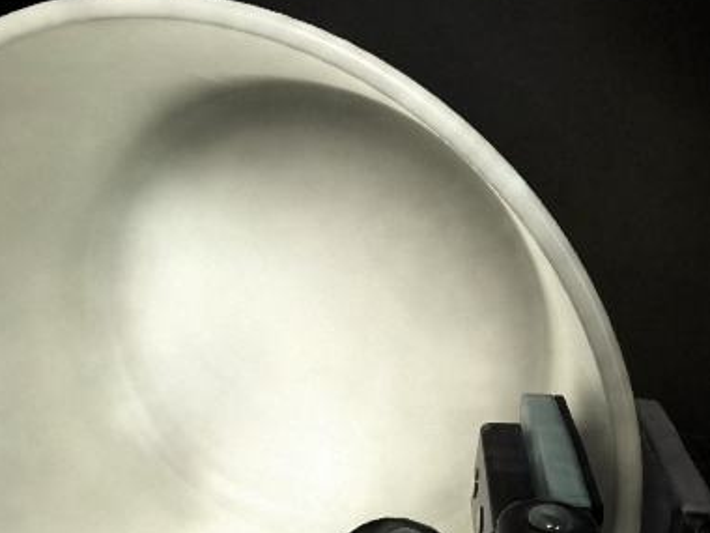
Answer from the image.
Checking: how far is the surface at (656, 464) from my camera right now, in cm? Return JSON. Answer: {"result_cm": 13.6}
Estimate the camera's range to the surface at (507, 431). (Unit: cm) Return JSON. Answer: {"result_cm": 15.5}
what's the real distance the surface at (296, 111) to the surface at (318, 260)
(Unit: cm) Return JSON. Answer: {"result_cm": 2.9}
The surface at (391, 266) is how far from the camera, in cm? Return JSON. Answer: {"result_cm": 19.9}
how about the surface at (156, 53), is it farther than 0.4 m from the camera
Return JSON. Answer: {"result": false}
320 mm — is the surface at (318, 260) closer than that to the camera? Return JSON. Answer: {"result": true}
